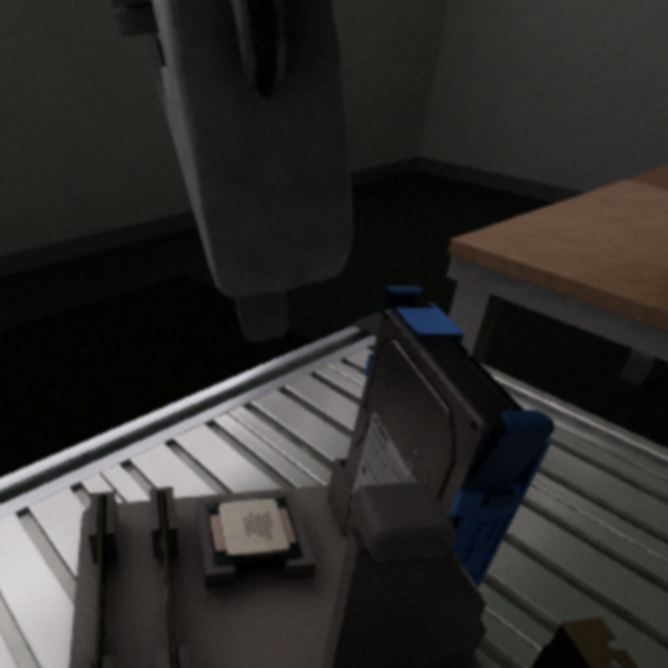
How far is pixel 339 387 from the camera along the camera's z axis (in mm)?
522

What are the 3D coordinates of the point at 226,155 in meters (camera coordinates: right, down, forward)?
(-0.025, -0.038, 0.128)

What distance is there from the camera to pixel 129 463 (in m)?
0.401

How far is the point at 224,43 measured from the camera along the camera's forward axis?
121mm

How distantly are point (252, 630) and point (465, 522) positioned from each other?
13.3 cm

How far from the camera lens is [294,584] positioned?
0.322m

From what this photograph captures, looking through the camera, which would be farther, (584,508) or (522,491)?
(584,508)

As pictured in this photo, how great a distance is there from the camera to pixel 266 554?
319 mm

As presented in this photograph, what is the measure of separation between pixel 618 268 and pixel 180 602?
0.846 metres

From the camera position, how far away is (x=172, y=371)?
1.829 meters

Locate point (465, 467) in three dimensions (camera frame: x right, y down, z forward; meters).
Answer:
(0.048, 0.054, 0.237)

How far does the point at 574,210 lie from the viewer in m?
1.204

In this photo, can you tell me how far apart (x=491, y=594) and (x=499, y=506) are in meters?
0.133

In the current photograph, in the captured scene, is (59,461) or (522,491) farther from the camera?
(59,461)

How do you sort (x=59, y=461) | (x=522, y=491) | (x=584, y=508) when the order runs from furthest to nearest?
1. (x=584, y=508)
2. (x=59, y=461)
3. (x=522, y=491)

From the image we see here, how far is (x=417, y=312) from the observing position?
0.997ft

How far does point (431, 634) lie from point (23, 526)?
0.256 m

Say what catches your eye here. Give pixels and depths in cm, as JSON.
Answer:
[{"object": "silver cpu", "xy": [250, 534], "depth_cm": 32.9}]
